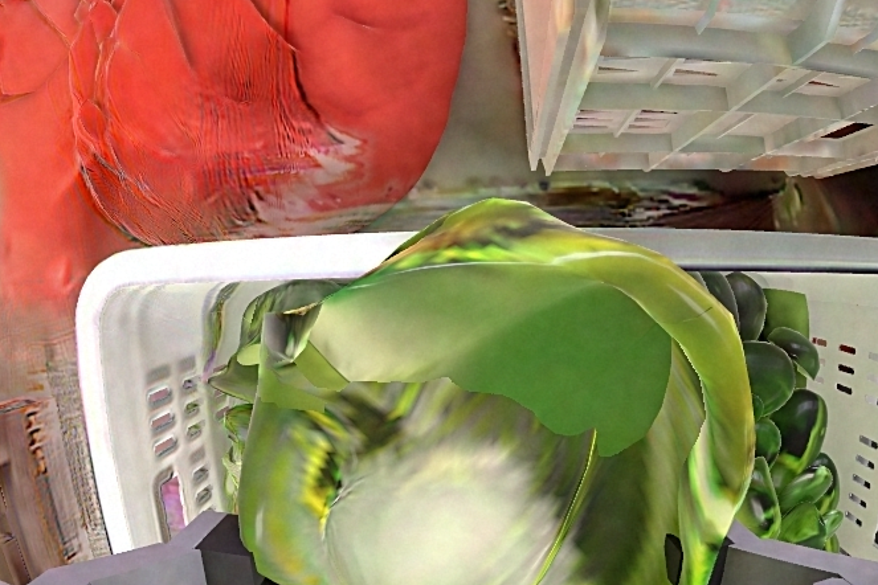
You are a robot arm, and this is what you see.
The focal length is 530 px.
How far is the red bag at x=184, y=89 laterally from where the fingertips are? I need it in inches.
Centering the tool tip on the red bag at x=184, y=89 calls for a sideways translation of 9.1 inches left.
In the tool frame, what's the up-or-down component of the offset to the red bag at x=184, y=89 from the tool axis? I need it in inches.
In the wrist view, the vertical jog that puts the tool tip in line with the red bag at x=184, y=89 is 8.5 inches up.
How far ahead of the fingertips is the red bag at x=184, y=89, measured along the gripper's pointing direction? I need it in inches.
For the fingertips to be even with the red bag at x=184, y=89, the arm must advance 12.2 inches.
